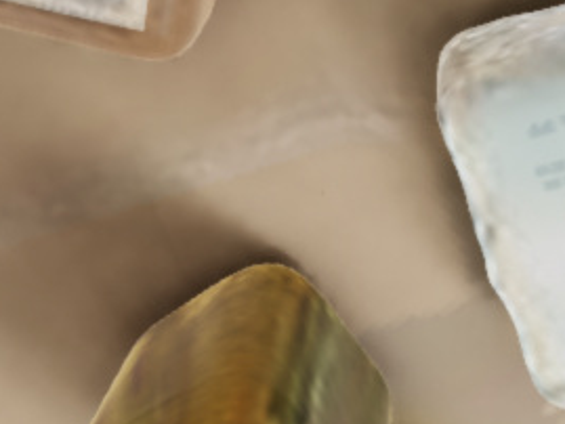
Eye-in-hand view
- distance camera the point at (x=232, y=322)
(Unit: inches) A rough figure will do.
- Somewhere near 13 in.
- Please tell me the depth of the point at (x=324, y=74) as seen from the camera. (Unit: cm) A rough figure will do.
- I'd estimate 33 cm.
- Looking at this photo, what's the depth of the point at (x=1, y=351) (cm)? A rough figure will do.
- Around 38 cm.
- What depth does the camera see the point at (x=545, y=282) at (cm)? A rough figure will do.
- I'd estimate 30 cm.
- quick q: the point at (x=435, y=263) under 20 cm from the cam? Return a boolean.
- false
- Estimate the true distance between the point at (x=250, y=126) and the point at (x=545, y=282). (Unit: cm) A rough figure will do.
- Just about 9 cm.
